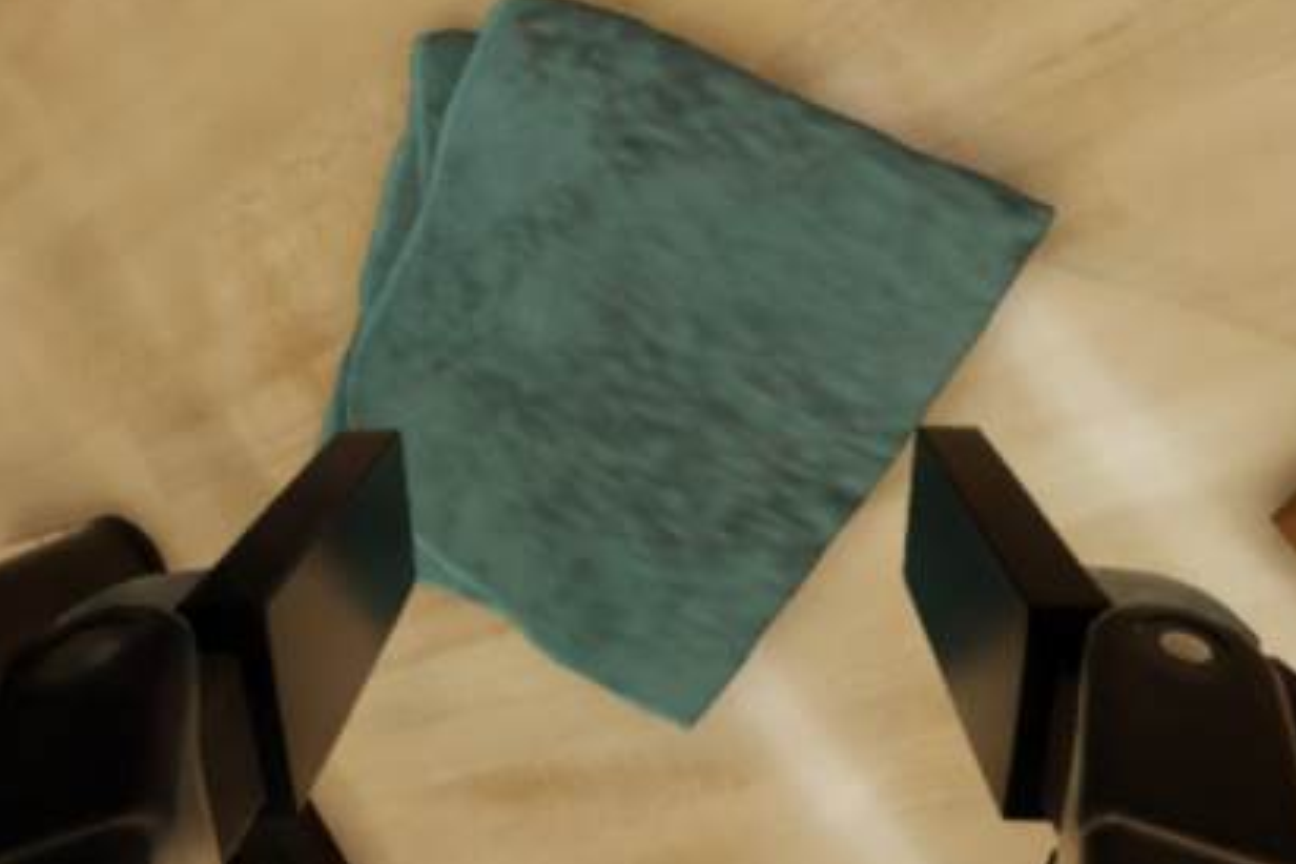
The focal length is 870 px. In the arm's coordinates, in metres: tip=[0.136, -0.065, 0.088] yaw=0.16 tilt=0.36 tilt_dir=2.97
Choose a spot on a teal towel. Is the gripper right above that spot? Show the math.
Teal towel: at (679, 219)
Going straight down, the gripper lands at: (838, 308)
Offset right in the picture ≈ -0.049 m
Offset up in the picture ≈ 0.024 m
Picture right, in the arm's axes = (cos(yaw), sin(yaw)) = (cos(0.16), sin(0.16)) = (0.987, 0.159)
Picture up, in the arm's axes = (-sin(yaw), cos(yaw)) = (-0.159, 0.987)
Move = offset right · picture right + offset up · picture up = -0.049 · (0.987, 0.159) + 0.024 · (-0.159, 0.987) = (-0.052, 0.016) m
New position = tip + move = (0.136, -0.065) + (-0.052, 0.016) = (0.084, -0.049) m
Distance to move = √((-0.052)² + 0.016²) = 0.054 m
Lined up (within 0.02 m)? 0.054 ≥ 0.02, so no
